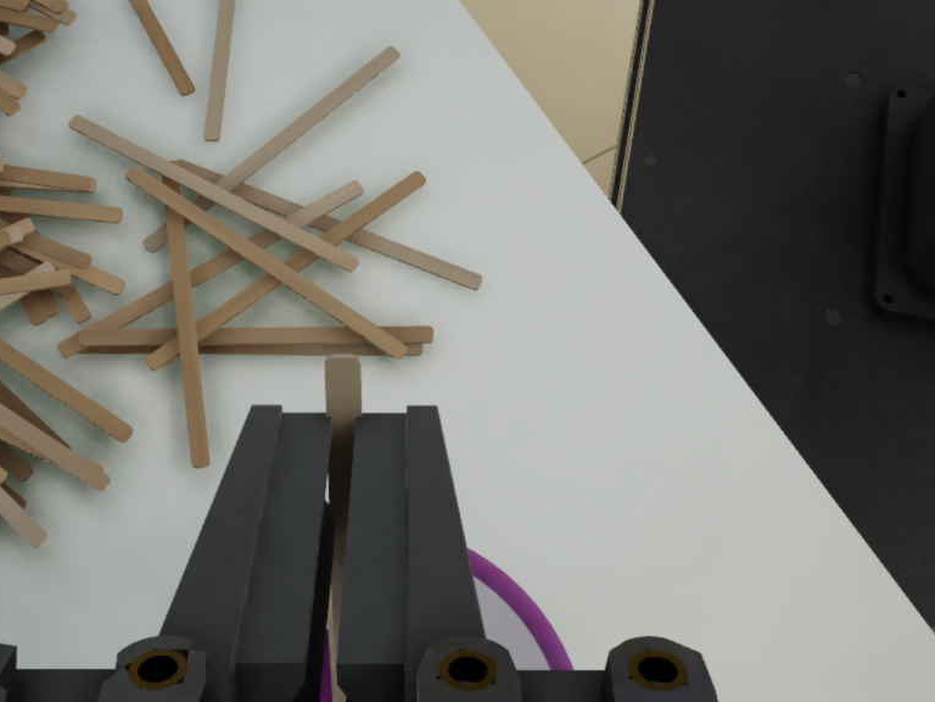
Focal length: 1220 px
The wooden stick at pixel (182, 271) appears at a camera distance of 37.7 centimetres.
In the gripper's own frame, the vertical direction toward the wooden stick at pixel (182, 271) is down.
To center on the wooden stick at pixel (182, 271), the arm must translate left.
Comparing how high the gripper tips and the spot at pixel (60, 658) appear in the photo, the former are higher.
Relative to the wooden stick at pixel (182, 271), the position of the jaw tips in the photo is lower.
